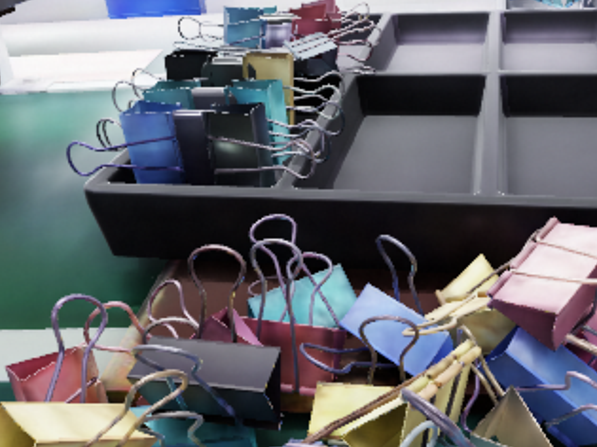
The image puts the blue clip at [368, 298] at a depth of 315 millimetres.
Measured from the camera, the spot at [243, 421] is 268 millimetres away.
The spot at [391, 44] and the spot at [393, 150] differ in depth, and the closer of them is the spot at [393, 150].
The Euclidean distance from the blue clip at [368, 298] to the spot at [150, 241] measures 158 millimetres.
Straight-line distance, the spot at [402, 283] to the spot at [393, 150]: 149 millimetres.
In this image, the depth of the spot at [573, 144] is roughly 474 millimetres.
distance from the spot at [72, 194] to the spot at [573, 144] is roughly 382 millimetres
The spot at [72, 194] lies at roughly 560 millimetres from the camera.
